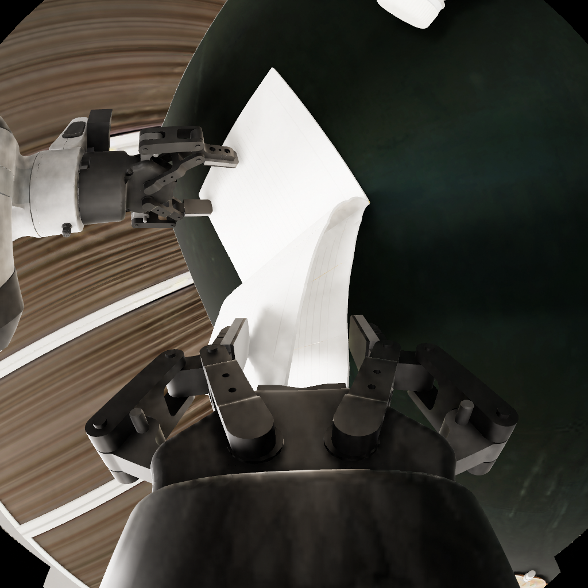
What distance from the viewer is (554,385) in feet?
0.367

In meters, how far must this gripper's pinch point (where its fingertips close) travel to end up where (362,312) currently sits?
0.087

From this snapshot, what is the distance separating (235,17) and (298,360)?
0.340 meters

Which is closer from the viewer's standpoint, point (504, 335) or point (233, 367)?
point (233, 367)

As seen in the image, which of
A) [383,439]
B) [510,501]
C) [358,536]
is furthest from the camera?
[510,501]

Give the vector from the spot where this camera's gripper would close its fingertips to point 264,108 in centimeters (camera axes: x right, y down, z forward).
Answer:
(-3.0, -19.2, 4.5)

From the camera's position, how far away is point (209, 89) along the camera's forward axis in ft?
0.795

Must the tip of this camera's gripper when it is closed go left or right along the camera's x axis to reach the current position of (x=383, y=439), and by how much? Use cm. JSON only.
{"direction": "right", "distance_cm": 2.1}

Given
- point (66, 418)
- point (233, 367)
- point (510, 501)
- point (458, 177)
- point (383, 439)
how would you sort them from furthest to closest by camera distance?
point (66, 418) > point (510, 501) > point (458, 177) > point (233, 367) > point (383, 439)

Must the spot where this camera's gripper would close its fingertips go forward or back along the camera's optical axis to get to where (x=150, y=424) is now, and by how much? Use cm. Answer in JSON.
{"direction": "back", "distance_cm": 8.2}

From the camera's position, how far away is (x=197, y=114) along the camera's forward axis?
0.277m

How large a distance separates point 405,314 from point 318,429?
148 mm

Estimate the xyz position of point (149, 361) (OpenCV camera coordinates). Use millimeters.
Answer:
(-492, 229, 791)

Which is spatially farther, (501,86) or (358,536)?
(501,86)

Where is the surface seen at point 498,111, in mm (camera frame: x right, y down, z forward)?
(111, -99, 89)

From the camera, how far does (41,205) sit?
14.6 cm

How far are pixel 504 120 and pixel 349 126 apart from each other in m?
0.105

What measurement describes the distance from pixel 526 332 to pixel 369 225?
0.134 meters

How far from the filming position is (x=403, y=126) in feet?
0.440

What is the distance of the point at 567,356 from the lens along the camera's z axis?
0.102 m

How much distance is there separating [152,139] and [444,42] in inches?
8.99

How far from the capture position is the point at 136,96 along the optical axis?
37.4cm

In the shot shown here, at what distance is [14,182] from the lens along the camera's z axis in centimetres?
11.4

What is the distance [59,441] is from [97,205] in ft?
2.897

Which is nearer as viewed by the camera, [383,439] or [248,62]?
[383,439]

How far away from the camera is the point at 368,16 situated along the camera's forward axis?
0.103 meters

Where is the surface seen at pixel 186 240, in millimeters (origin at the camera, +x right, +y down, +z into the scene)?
(-189, -94, 438)
